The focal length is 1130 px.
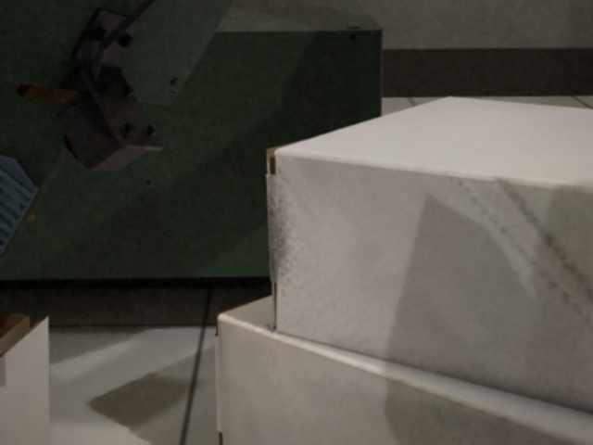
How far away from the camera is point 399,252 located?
0.56m

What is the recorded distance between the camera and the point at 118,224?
865mm

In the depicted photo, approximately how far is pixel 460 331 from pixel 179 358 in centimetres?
36.4

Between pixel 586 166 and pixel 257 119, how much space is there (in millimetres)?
359

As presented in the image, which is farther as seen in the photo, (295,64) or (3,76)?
(295,64)

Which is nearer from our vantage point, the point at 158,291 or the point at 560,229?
the point at 560,229

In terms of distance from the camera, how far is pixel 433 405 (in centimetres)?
54.8

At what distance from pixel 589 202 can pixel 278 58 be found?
0.39 meters

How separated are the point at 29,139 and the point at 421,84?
1731mm

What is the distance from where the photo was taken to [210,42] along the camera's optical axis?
2.724 ft

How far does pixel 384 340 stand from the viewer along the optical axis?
0.58 m

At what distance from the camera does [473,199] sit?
529mm

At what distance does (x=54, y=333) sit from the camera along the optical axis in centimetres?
91.9

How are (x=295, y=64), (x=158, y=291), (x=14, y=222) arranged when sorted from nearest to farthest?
(x=14, y=222) < (x=295, y=64) < (x=158, y=291)

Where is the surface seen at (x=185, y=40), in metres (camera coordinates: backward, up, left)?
(-0.428, 0.069, 0.042)

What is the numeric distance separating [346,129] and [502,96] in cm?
152.6

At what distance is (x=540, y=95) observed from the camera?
2117 millimetres

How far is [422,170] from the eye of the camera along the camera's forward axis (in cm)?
54.3

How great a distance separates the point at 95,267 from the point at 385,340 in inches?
14.18

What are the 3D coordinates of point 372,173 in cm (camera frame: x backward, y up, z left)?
(-56.1, 2.4, -3.8)

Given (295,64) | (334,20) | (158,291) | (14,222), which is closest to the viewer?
(14,222)

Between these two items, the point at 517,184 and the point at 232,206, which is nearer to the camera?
the point at 517,184

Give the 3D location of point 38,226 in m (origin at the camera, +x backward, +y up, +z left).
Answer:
(-0.865, -0.003, 0.198)
